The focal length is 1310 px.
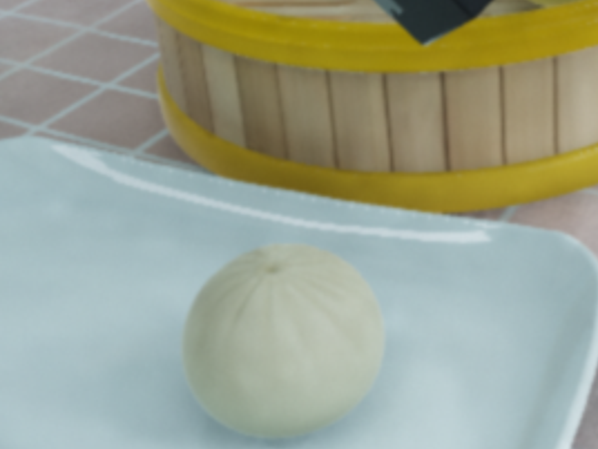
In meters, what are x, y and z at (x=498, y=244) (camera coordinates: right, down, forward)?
(0.057, 0.006, 0.373)

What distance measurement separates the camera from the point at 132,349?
14.92 inches

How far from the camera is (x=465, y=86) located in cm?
41.1

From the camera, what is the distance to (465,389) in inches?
13.49

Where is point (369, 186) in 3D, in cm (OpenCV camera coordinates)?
(2.3, -1.2, 43.3)

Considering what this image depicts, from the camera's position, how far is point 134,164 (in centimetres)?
43.7

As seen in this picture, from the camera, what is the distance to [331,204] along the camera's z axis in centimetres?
40.7

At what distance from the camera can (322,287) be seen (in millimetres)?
327

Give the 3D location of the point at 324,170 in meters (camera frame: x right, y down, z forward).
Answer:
(0.009, -0.018, 0.438)

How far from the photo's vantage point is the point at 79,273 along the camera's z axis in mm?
415

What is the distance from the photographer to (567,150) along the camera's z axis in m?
0.429

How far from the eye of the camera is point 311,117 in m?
0.431
